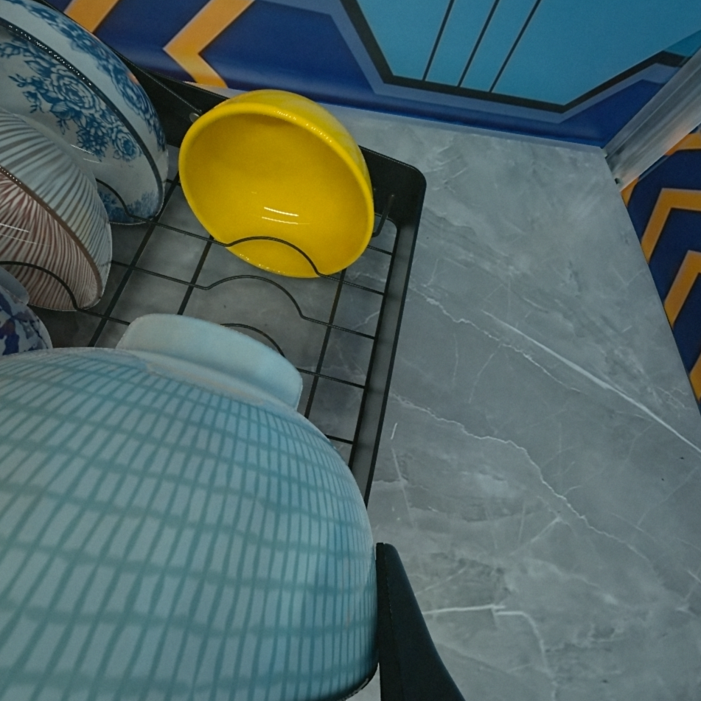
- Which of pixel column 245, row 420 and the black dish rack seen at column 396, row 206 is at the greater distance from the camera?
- Seen from the camera, of pixel column 245, row 420 and the black dish rack seen at column 396, row 206 the further one is the black dish rack seen at column 396, row 206.
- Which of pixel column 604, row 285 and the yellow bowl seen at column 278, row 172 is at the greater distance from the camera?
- Seen from the camera, of pixel column 604, row 285 and the yellow bowl seen at column 278, row 172 the further one is pixel column 604, row 285.
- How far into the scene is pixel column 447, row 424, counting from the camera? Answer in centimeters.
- Pixel column 447, row 424 sits 26.2 cm from the camera.
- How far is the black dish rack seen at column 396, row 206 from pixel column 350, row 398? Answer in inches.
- Between the black dish rack seen at column 396, row 206 and pixel column 350, row 398, the distance is 5.7 in.
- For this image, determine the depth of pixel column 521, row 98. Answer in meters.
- Seen from the camera, pixel column 521, row 98 lies at a depth of 0.390 m.
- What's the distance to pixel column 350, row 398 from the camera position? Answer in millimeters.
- From the viewpoint of this photo, pixel column 350, row 398 is 255 mm away.
